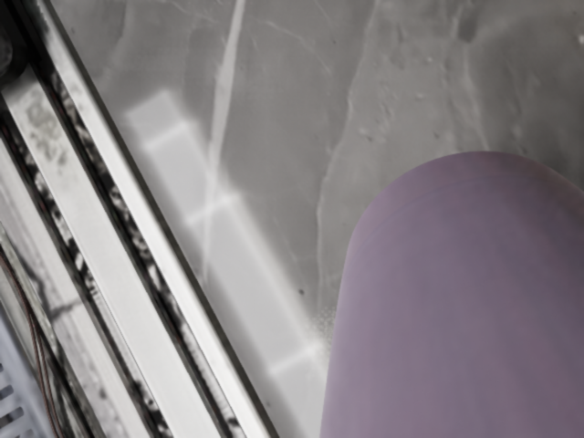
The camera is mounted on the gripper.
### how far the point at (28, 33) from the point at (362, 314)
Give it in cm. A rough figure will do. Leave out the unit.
25

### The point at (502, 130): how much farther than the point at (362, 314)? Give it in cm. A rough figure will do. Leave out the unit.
13

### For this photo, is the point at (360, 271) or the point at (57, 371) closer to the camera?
point at (360, 271)

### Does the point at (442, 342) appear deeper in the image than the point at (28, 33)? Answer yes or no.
no

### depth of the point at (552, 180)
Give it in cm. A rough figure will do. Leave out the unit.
14

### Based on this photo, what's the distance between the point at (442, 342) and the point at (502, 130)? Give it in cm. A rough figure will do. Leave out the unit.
17

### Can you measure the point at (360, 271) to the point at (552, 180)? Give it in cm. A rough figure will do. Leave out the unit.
4

